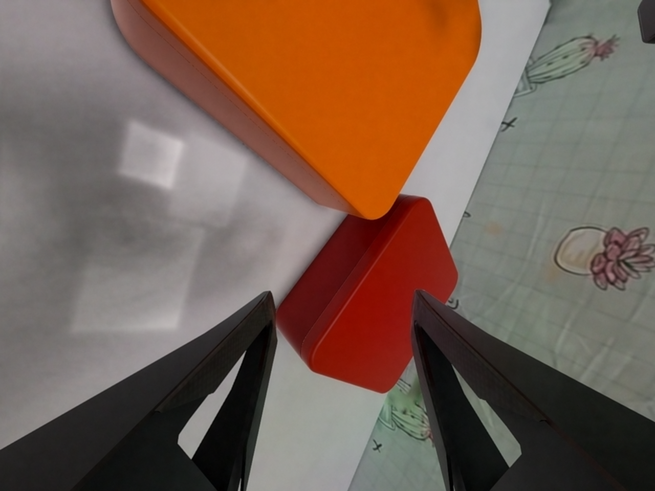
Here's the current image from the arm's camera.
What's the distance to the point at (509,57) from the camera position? 13.6 in.
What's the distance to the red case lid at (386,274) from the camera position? 8.1 in.
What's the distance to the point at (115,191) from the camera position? 5.2 in.
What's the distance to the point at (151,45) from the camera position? 4.0 in.
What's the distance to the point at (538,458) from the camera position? 1.5 in.
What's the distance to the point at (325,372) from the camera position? 7.7 in.
